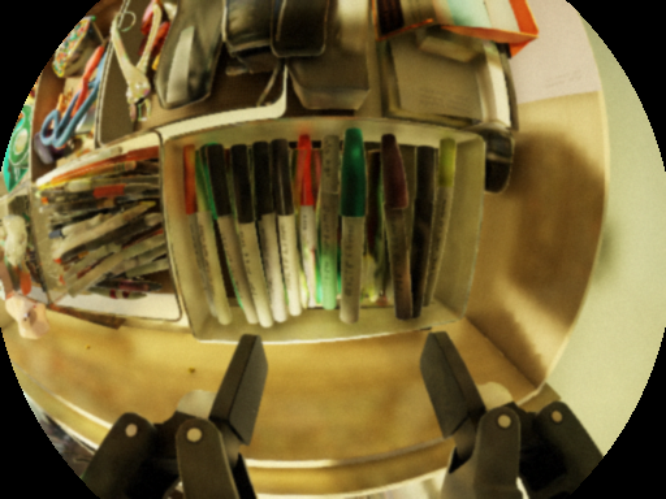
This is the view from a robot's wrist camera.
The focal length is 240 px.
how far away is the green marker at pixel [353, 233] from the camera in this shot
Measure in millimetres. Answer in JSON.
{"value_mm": 150}
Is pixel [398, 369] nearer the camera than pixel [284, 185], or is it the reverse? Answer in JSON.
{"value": "pixel [284, 185]"}
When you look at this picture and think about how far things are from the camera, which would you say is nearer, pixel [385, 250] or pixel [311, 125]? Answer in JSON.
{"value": "pixel [311, 125]"}
